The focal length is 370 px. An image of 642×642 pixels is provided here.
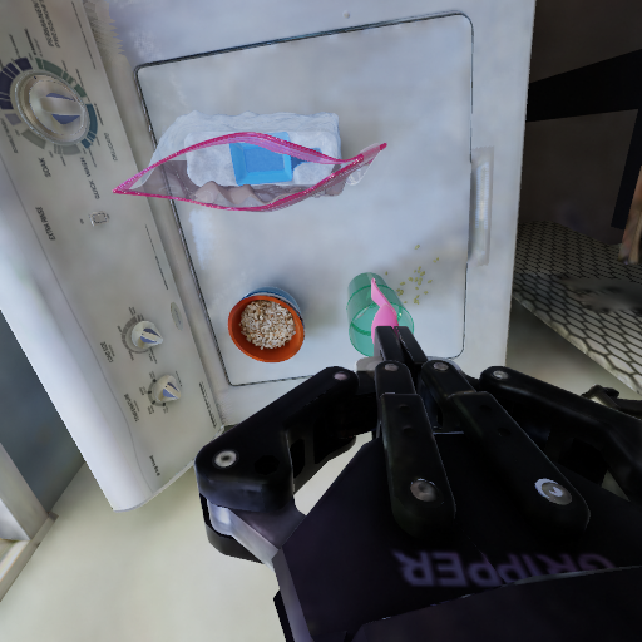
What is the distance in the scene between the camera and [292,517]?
0.082 meters

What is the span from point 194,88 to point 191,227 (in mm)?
185

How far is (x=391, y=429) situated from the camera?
0.090 m

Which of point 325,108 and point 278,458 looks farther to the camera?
point 325,108

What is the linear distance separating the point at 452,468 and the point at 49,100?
1.672ft

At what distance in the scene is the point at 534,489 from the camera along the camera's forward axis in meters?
0.073

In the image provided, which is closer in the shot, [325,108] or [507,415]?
[507,415]

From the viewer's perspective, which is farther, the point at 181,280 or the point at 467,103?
the point at 181,280

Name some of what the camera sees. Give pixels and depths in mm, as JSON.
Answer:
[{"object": "pink utensil", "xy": [384, 311], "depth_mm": 186}, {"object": "clear plastic bag", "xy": [205, 161], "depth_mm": 495}, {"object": "orange bowl", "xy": [270, 355], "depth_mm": 586}, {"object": "small washer knob", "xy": [141, 337], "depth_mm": 513}, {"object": "oats", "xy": [272, 320], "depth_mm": 571}]

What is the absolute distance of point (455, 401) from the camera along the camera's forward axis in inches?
4.01

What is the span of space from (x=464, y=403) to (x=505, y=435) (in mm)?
14

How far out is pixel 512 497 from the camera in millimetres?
77

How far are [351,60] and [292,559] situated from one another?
561mm

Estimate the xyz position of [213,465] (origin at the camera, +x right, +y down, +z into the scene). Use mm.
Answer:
(-25, 33, 84)

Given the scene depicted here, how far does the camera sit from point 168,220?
0.556m

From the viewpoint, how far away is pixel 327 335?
0.640m

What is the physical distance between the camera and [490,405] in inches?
3.89

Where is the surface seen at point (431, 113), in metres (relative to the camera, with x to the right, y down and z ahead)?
(0.152, -0.284, 0.502)
